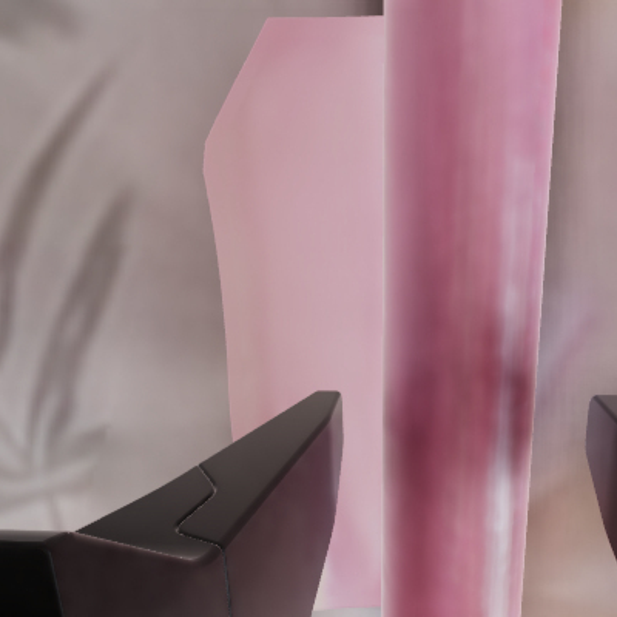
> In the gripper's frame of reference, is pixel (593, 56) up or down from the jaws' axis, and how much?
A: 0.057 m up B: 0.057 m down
A
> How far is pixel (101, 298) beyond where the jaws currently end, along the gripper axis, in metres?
0.014 m.
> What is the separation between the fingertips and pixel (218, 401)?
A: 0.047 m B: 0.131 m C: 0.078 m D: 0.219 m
A
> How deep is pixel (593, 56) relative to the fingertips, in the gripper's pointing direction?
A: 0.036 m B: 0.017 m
B
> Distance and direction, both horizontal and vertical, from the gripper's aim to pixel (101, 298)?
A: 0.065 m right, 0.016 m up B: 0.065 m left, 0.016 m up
B
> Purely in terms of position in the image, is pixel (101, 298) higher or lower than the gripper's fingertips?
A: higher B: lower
A
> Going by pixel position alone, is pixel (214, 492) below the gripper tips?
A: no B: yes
B
